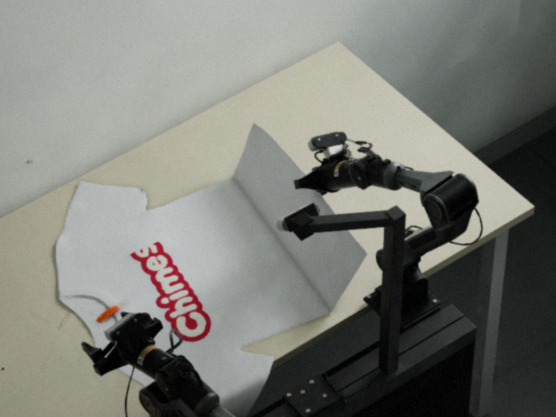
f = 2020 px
Q: How far into the scene is pixel <23, 130>, counting from the camera? Round it.
A: The camera is separated from pixel <23, 130> by 14 feet.
Q: Work out how far pixel <236, 29> is from pixel <336, 273>. Round it.
A: distance from pixel <236, 29> to pixel <336, 273> is roughly 2 feet
Q: How far from the camera would you say pixel <334, 394> is? Round it.
A: Pixel <334, 394> sits 14 feet from the camera.
Q: what depth is pixel <143, 192> at
Round it.
A: From where the picture was taken, pixel <143, 192> is about 15 feet away.
